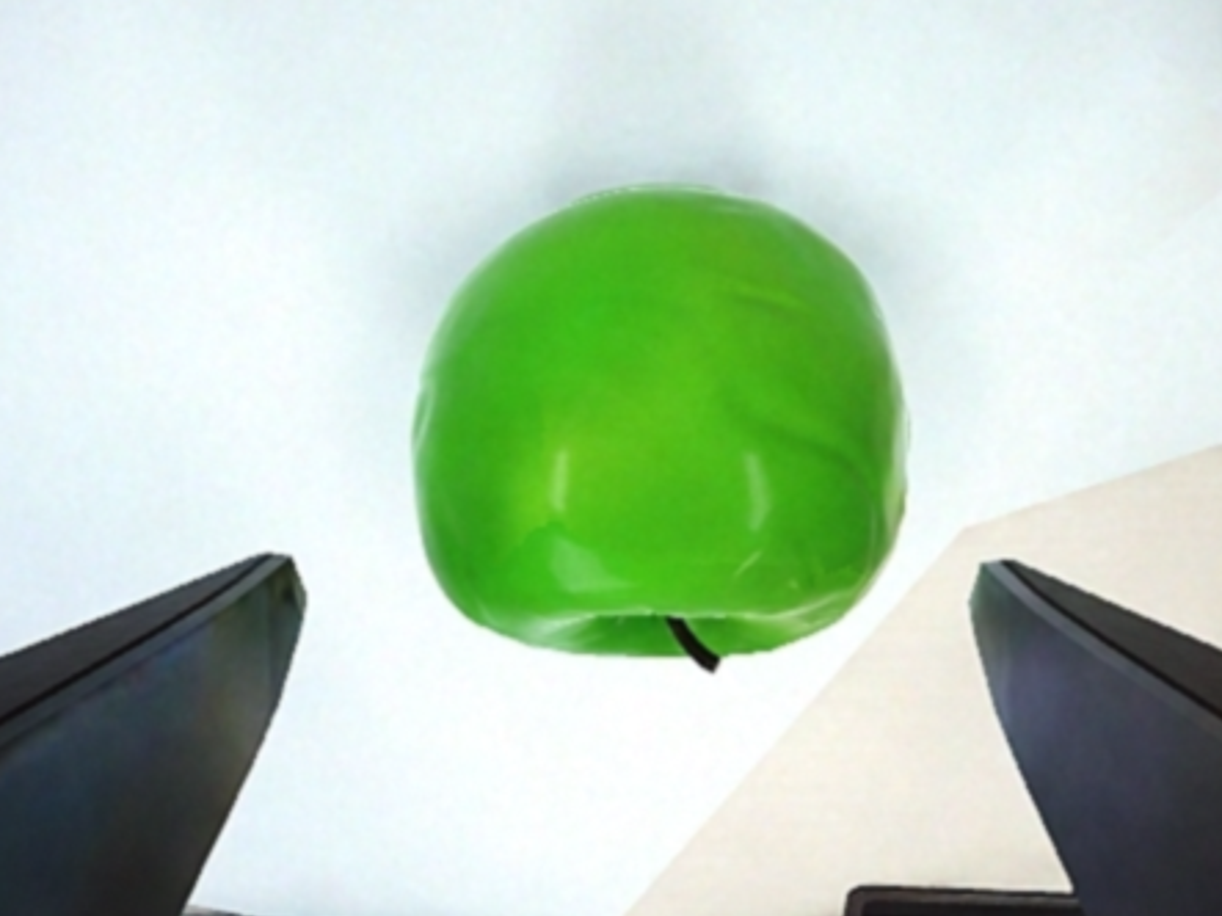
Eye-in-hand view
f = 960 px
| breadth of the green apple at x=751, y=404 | 6.8cm. |
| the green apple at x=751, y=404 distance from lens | 11.9cm. |
